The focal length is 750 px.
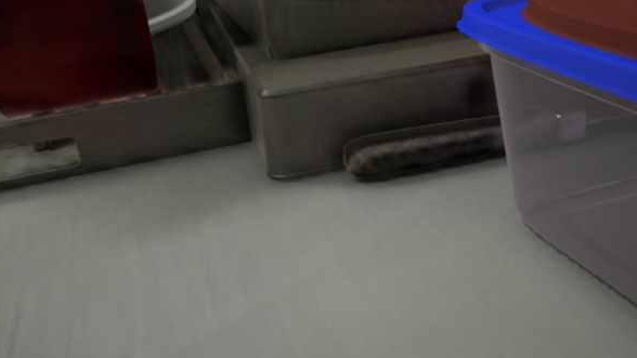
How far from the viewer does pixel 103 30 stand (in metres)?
0.389

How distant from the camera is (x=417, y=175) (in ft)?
1.138

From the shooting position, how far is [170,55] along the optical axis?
59.5cm

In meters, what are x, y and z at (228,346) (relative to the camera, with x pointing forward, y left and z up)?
(0.243, 0.029, -0.054)

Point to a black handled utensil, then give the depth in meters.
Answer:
[362, 149], 0.340 meters

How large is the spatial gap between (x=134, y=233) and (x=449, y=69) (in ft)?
0.535

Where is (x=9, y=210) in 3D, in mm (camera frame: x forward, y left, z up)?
(361, 150, -15)

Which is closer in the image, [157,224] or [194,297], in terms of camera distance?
[194,297]

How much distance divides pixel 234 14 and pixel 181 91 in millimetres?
125

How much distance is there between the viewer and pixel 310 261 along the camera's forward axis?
0.287m

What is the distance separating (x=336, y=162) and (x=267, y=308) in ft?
0.377

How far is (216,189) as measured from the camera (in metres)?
0.357

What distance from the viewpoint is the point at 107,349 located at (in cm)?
24.8

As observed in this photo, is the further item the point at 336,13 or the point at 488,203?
the point at 336,13

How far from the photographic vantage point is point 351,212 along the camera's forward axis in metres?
0.320

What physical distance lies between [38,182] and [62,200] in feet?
0.099

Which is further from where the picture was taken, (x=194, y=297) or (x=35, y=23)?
(x=35, y=23)

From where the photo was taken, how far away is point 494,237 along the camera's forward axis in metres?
0.288
